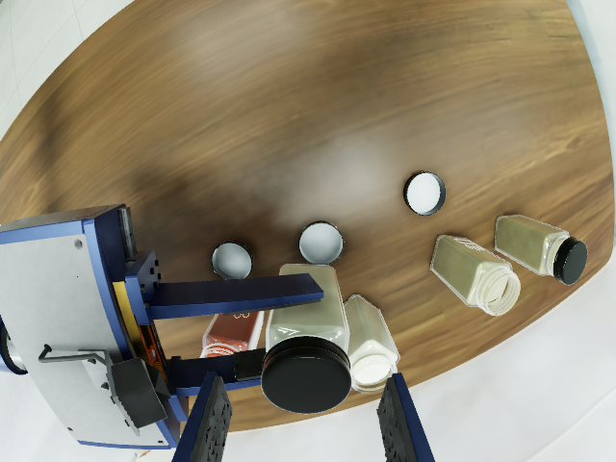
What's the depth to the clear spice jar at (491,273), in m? approx. 0.174 meters
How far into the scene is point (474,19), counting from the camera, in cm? approx. 19.9 centimeters
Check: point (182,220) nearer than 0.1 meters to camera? nope
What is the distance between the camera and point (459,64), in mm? approx. 215 millimeters
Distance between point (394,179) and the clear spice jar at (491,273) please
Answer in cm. approx. 12.2 centimeters
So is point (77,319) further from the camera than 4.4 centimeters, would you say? yep
